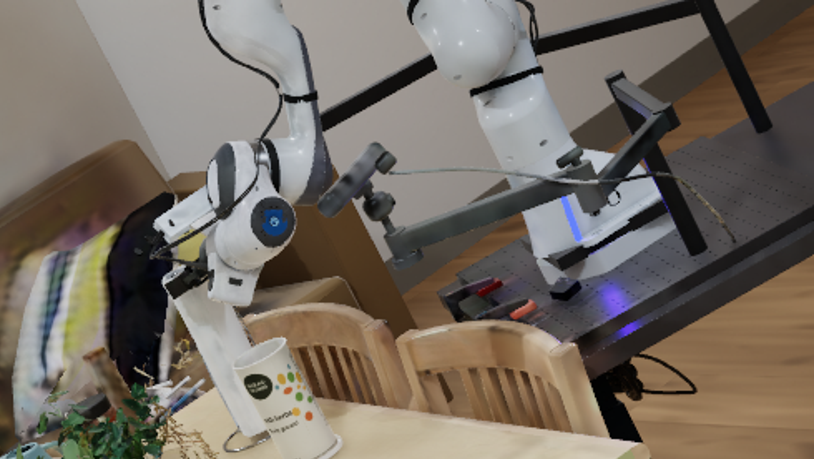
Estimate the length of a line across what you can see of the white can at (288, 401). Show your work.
True size: about 8.1 cm
Edges: (260, 416), (310, 390)
Apparent size = sqrt((310 - 260)^2 + (416 - 390)^2) = 56 px
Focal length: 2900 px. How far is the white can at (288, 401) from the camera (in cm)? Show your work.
Depth = focal length * true size / apparent size = 2900 * 8.1 / 56 = 419.5 cm
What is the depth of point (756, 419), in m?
5.628
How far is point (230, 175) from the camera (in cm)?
414.0
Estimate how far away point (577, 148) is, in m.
3.619
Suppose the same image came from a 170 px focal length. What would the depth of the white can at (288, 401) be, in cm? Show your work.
Depth = focal length * true size / apparent size = 170 * 8.1 / 56 = 24.6 cm
